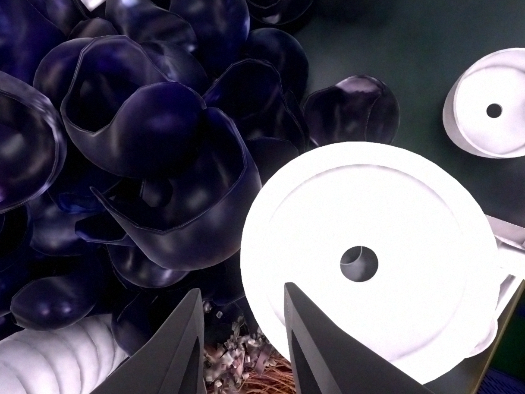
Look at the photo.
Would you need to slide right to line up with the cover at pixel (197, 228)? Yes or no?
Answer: no
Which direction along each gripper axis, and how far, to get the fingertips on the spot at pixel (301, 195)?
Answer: It's 2.7 centimeters right, 1.7 centimeters up and 4.4 centimeters forward.
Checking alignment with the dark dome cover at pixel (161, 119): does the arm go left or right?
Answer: Left for the dark dome cover at pixel (161, 119).
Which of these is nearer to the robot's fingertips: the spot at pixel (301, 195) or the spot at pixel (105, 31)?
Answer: My pick is the spot at pixel (301, 195).
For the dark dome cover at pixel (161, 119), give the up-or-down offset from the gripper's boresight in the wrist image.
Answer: Roughly 2.8 centimeters up.
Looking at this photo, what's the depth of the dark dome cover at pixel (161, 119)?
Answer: That's 21.8 centimeters.
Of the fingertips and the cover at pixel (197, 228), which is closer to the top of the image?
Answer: The cover at pixel (197, 228) is nearer the top of the image than the fingertips.
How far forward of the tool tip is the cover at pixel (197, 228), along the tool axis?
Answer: Roughly 7.3 centimeters.
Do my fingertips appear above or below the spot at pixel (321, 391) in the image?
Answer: The fingertips appear above the spot at pixel (321, 391) in the image.
